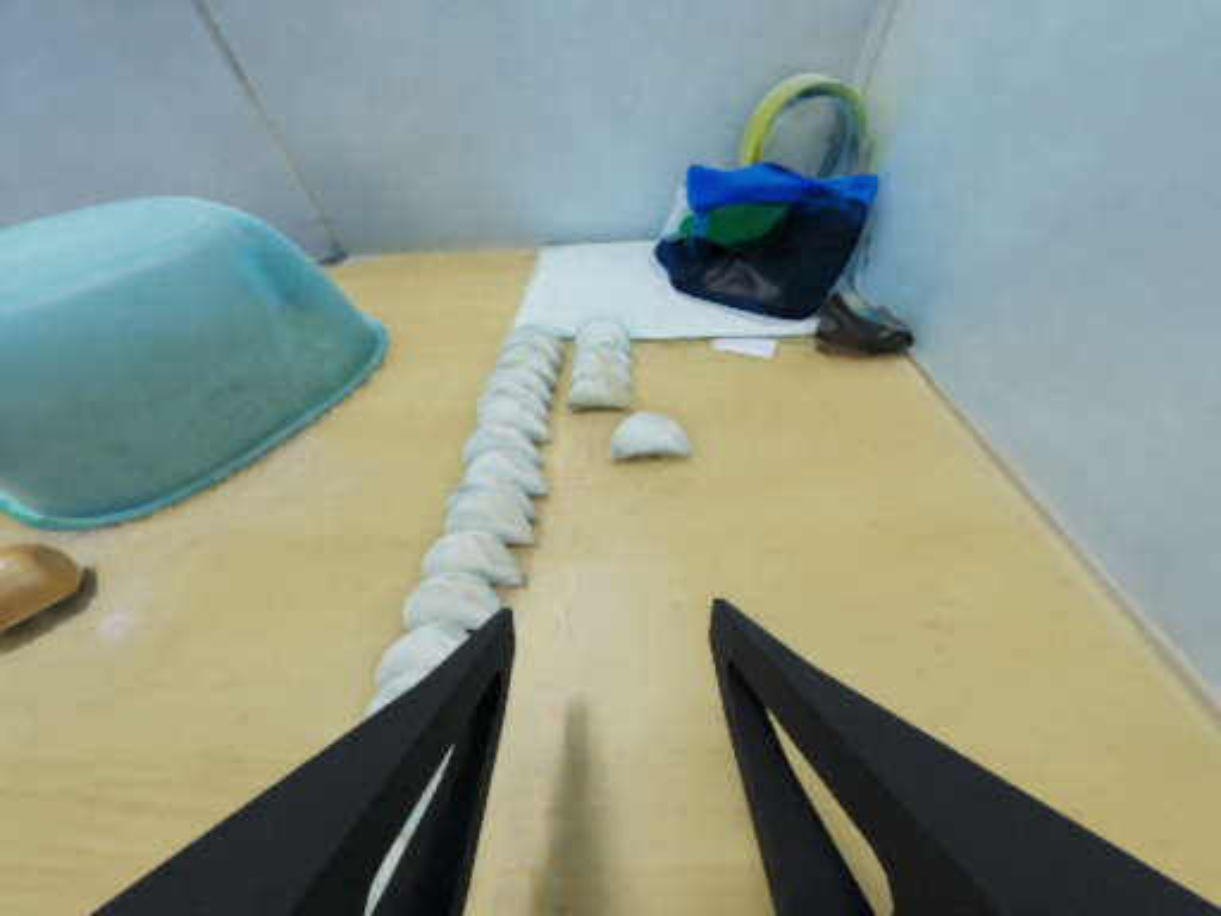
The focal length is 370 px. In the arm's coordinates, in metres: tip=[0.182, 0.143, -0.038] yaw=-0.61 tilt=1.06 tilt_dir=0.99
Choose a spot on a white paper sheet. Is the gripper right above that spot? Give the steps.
White paper sheet: pixel (602, 265)
Where the gripper would land: (616, 665)
Gap right in the picture: about -0.004 m
Gap up in the picture: about 0.348 m
Picture right, in the arm's axes = (cos(yaw), sin(yaw)) = (cos(-0.61), sin(-0.61)) = (0.820, -0.573)
Picture up, in the arm's axes = (-sin(yaw), cos(yaw)) = (0.573, 0.820)
Move = gap right * picture right + gap up * picture up = -0.004 * (0.820, -0.573) + 0.348 * (0.573, 0.820) = (0.196, 0.288) m
Target = tip + move = (0.182, 0.143) + (0.196, 0.288) = (0.378, 0.431) m
Distance to move = sqrt(0.196^2 + 0.288^2) = 0.348 m
Lined up (within 0.02 m)? 0.348 >= 0.02, so no
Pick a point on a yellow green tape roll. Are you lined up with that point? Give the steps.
Yellow green tape roll: pixel (769, 115)
Where the gripper would land: (616, 665)
Gap right in the picture: about 0.127 m
Gap up in the picture: about 0.345 m
Picture right, in the arm's axes = (cos(yaw), sin(yaw)) = (cos(-0.61), sin(-0.61)) = (0.820, -0.573)
Picture up, in the arm's axes = (-sin(yaw), cos(yaw)) = (0.573, 0.820)
Move = gap right * picture right + gap up * picture up = 0.127 * (0.820, -0.573) + 0.345 * (0.573, 0.820) = (0.302, 0.210) m
Target = tip + move = (0.182, 0.143) + (0.302, 0.210) = (0.484, 0.353) m
Distance to move = sqrt(0.302^2 + 0.210^2) = 0.368 m
Lined up (within 0.02 m)? 0.368 >= 0.02, so no
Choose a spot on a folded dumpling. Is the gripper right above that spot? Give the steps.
Folded dumpling: pixel (604, 390)
Where the gripper would land: (616, 665)
Gap right in the picture: about -0.003 m
Gap up in the picture: about 0.152 m
Picture right, in the arm's axes = (cos(yaw), sin(yaw)) = (cos(-0.61), sin(-0.61)) = (0.820, -0.573)
Picture up, in the arm's axes = (-sin(yaw), cos(yaw)) = (0.573, 0.820)
Move = gap right * picture right + gap up * picture up = -0.003 * (0.820, -0.573) + 0.152 * (0.573, 0.820) = (0.085, 0.126) m
Target = tip + move = (0.182, 0.143) + (0.085, 0.126) = (0.267, 0.269) m
Distance to move = sqrt(0.085^2 + 0.126^2) = 0.152 m
Lined up (within 0.02 m)? 0.152 >= 0.02, so no
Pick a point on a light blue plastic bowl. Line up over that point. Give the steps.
Light blue plastic bowl: pixel (168, 330)
Where the gripper would land: (616, 665)
Gap right in the picture: about -0.220 m
Gap up in the picture: about 0.142 m
Picture right, in the arm's axes = (cos(yaw), sin(yaw)) = (cos(-0.61), sin(-0.61)) = (0.820, -0.573)
Picture up, in the arm's axes = (-sin(yaw), cos(yaw)) = (0.573, 0.820)
Move = gap right * picture right + gap up * picture up = -0.220 * (0.820, -0.573) + 0.142 * (0.573, 0.820) = (-0.099, 0.242) m
Target = tip + move = (0.182, 0.143) + (-0.099, 0.242) = (0.083, 0.385) m
Distance to move = sqrt((-0.099)^2 + 0.242^2) = 0.261 m
Lined up before the move (within 0.02 m)? 0.261 >= 0.02, so no
